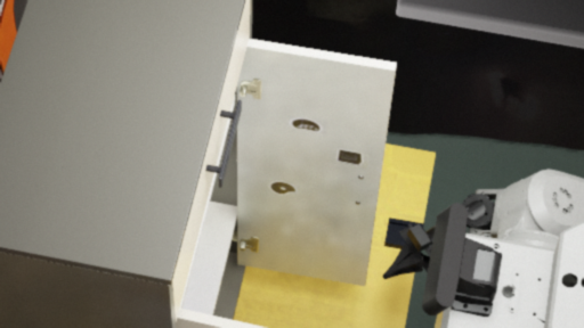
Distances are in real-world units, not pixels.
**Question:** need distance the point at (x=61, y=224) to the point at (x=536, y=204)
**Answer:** approximately 0.82 m

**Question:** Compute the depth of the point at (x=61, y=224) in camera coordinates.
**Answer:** approximately 2.57 m

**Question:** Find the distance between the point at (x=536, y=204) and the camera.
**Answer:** approximately 2.96 m

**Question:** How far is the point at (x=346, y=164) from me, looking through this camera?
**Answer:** approximately 3.21 m

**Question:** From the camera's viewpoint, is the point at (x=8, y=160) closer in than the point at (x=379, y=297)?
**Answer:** yes

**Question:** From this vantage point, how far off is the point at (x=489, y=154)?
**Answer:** approximately 4.80 m

